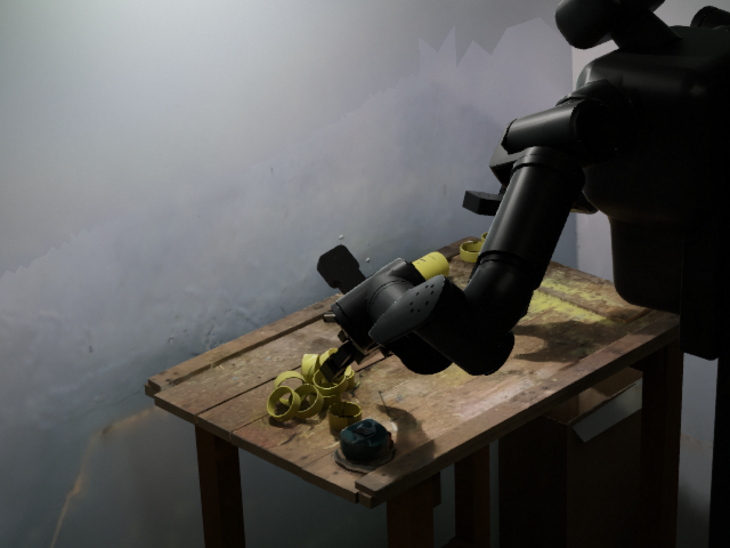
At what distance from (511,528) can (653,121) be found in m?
1.563

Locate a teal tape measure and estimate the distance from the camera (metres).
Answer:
[370,435], 2.624 metres

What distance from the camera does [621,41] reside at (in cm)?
244.1

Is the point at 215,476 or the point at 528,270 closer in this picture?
the point at 528,270

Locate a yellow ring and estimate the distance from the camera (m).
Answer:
(338, 421), 2.699 m

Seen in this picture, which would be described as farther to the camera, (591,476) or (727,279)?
(591,476)

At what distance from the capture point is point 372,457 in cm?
261.5

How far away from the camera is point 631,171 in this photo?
93.58 inches

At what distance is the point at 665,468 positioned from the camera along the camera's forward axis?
310.9 cm

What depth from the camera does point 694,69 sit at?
90.71 inches

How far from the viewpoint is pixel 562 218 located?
2228 mm

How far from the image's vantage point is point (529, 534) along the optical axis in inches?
144.59

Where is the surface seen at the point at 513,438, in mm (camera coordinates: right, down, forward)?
(302, 334, 3618)

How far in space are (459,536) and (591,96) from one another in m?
1.457

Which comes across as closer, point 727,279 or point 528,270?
point 528,270

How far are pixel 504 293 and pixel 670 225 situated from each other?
354 millimetres

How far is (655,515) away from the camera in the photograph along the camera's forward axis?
3.152 metres

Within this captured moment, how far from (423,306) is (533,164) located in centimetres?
24.2

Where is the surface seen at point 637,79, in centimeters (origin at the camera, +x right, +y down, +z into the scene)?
(35.6, -25.4, 233.5)
